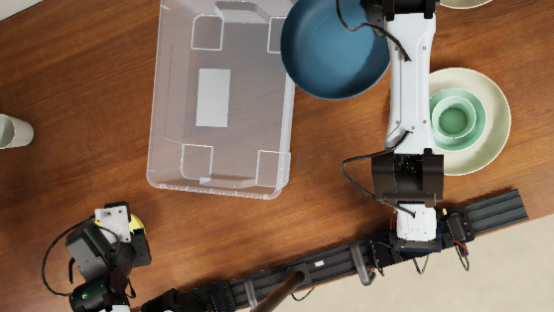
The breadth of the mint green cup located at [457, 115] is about 8 cm.
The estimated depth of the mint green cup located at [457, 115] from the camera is 124 cm.
